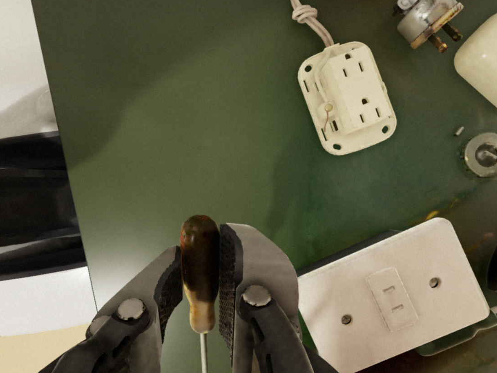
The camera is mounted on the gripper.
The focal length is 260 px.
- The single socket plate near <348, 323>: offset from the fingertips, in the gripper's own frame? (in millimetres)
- The hand-frame displacement from the fingertips to the single socket plate near <348, 323> is 99 millimetres to the right, 73 millimetres down and 17 millimetres forward.
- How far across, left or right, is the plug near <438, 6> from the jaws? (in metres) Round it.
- That's 0.17 metres to the right.
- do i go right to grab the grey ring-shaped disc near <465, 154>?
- yep
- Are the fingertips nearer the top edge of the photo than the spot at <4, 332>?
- Yep.
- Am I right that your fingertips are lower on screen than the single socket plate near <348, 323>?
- Nope.
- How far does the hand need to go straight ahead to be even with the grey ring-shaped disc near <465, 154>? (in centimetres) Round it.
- The grey ring-shaped disc near <465, 154> is 11 centimetres ahead.
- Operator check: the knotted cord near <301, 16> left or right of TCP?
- My answer: right.
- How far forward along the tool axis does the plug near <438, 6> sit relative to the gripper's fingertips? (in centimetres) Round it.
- 13 centimetres forward.
